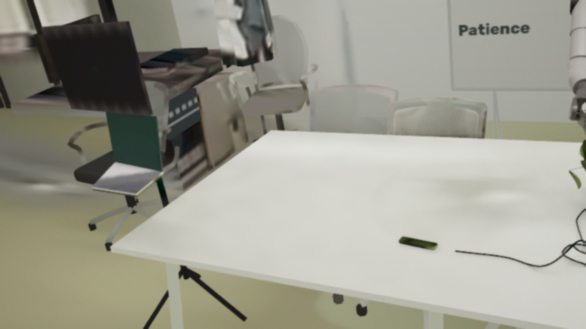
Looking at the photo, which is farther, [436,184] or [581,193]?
[436,184]

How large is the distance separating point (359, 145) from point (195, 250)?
3.270ft

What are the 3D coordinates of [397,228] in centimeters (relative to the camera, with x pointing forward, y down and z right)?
(209.2, 22.4, 36.4)

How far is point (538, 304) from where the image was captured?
1.63 m

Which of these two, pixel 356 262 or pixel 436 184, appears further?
pixel 436 184

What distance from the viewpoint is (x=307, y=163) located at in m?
2.72

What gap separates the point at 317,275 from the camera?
1.91 meters

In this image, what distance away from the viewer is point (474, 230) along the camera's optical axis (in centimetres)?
200.7

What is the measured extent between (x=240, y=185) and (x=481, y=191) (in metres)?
1.00

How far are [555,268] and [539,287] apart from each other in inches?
4.23

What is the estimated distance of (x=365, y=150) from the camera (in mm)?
2749

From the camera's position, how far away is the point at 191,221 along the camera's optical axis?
2.39m

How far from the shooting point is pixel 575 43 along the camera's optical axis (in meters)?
2.24

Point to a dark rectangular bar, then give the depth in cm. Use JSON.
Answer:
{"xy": [424, 245], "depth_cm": 195.4}

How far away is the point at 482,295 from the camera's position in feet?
5.58

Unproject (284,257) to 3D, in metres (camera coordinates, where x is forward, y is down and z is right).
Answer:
(2.041, 0.314, -0.027)

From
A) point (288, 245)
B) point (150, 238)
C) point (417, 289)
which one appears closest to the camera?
point (417, 289)

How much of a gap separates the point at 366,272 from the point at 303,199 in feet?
1.93
